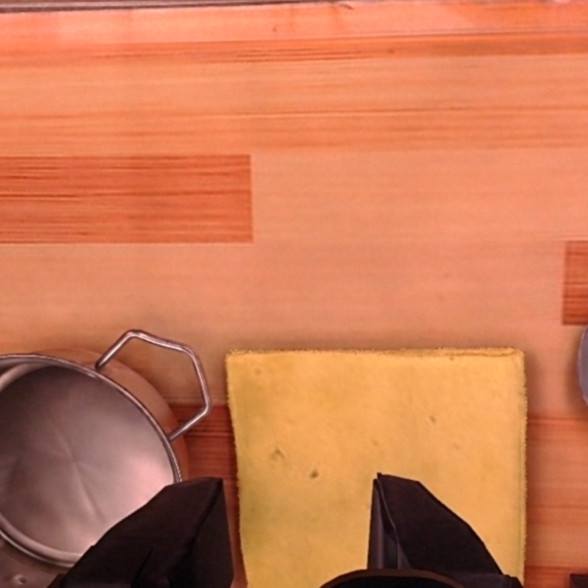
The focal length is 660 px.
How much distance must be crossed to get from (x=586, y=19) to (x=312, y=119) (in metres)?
0.095

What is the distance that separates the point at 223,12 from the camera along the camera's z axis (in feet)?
0.739

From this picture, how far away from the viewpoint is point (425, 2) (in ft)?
0.713

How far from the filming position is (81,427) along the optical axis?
25.2 centimetres

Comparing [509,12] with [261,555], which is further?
[261,555]

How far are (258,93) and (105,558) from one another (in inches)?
6.57

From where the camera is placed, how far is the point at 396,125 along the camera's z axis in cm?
22.4

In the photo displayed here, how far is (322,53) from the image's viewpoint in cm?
22.3

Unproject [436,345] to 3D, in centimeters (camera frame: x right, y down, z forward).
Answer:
(5.1, 1.8, 23.4)

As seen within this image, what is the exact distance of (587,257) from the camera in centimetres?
22.3

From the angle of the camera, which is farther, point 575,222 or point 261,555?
point 261,555

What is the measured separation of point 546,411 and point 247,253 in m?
0.122

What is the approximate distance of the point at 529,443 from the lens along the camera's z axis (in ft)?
0.772

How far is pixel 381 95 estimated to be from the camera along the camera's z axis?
0.223 metres

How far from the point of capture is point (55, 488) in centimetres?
25.7

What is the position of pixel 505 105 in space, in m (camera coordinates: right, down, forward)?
(0.071, -0.063, 0.219)

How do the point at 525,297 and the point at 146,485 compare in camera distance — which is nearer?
the point at 525,297

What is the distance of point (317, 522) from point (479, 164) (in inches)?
5.53

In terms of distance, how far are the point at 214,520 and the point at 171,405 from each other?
0.122 m

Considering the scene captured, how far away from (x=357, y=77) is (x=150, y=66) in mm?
72

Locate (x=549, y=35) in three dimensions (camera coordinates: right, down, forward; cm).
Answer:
(8.4, -8.5, 21.4)
